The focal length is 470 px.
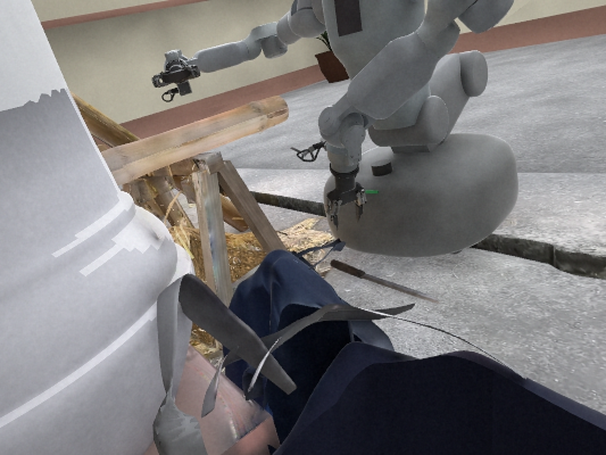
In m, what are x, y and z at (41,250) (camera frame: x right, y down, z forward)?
(-0.228, 0.020, 0.421)

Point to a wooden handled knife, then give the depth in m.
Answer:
[351, 269], 1.400 m

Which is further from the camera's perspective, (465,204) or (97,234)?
(465,204)

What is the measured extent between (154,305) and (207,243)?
2.284 feet

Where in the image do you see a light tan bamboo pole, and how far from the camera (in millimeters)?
[201, 131], 1184 millimeters

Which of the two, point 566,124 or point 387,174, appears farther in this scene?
point 566,124

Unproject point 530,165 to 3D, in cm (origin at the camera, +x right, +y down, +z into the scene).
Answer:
(93.4, -25.4, 191.8)

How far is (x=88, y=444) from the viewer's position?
425 millimetres

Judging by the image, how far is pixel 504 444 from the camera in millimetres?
503

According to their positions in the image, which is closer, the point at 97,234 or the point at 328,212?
the point at 97,234

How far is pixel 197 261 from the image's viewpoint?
1.305 meters

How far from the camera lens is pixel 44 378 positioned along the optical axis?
391 millimetres

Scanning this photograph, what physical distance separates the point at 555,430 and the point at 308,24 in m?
1.240

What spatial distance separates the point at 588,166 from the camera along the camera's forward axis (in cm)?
175.5

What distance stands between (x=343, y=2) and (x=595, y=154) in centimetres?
127.2

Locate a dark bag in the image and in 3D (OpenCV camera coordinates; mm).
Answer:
(461, 402), at (177, 195, 525)

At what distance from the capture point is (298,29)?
1429mm

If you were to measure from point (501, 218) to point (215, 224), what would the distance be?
2.619ft

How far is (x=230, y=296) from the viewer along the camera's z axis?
4.000 feet

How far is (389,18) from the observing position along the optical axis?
1.165 metres
